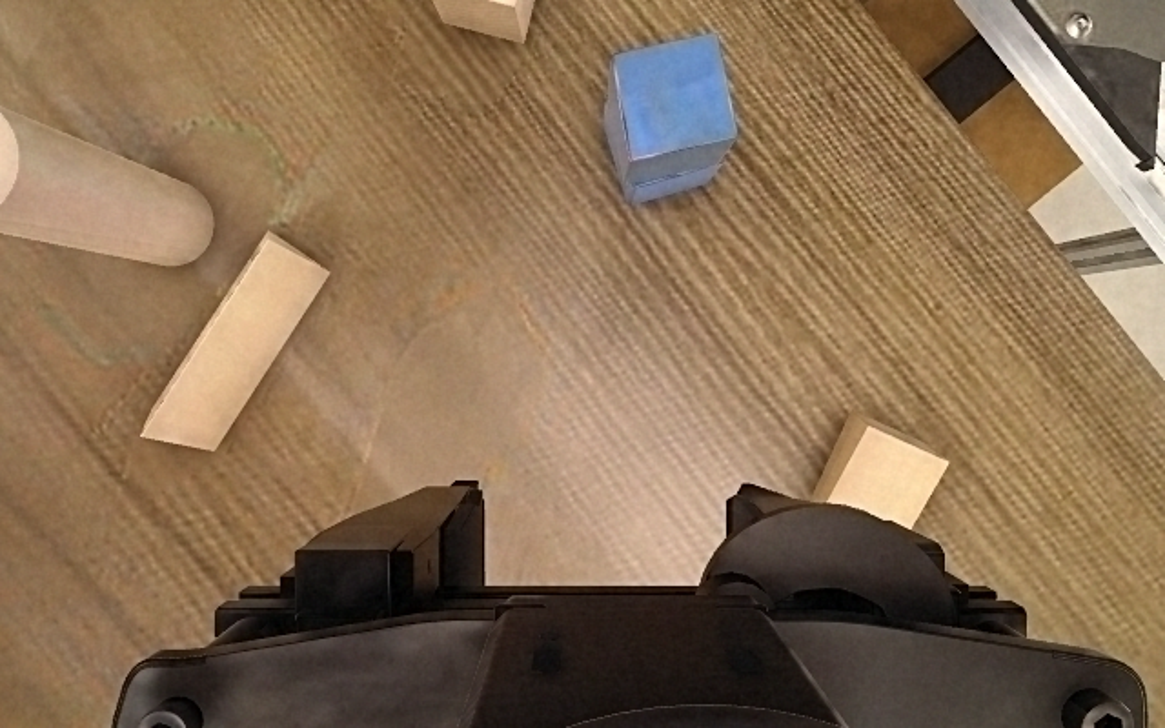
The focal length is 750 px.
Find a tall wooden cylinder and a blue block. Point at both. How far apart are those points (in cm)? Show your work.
Tall wooden cylinder: pixel (115, 201), depth: about 20.4 cm
Blue block: pixel (658, 133), depth: about 20.0 cm
Gap across the image: about 14.8 cm
Depth gap = 20.4 - 20.0 = 0.4 cm
Straight-line distance = sqrt(gap across the image^2 + depth gap^2) = sqrt(14.8^2 + 0.4^2) = 14.8 cm
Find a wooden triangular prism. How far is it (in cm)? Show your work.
Location: (235, 337)
Opposite edges: (174, 443), (299, 251)
Size in the image = sqrt((299 - 174)^2 + (443 - 251)^2) = 229 px
Physical size: about 7.5 cm
Depth = focal length * physical size / size in the image = 750 * 7.5 / 229 = 24.6 cm
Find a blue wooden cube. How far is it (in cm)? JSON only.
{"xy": [701, 175], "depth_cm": 24.0}
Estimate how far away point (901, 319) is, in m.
0.260
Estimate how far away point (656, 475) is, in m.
0.261
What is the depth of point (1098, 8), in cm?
24.7
